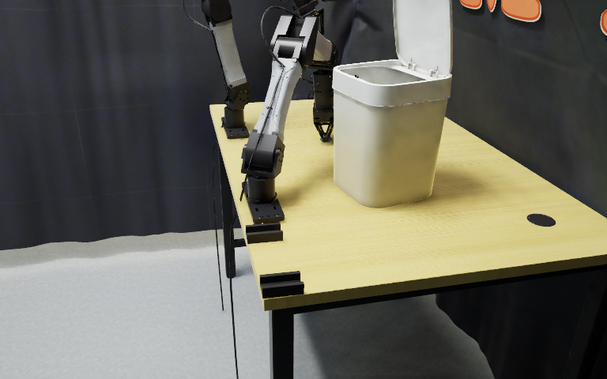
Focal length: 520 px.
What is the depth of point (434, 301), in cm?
208.4
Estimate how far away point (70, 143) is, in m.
2.06
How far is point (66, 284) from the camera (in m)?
2.16
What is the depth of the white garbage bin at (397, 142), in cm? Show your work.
Real span ~ 25.3 cm
Opposite edges: (333, 104), (446, 104)
Span in the image = 446 - 333 = 113 px
Depth = focal length * real span / span in the image = 520 * 25.3 / 113 = 116.4 cm
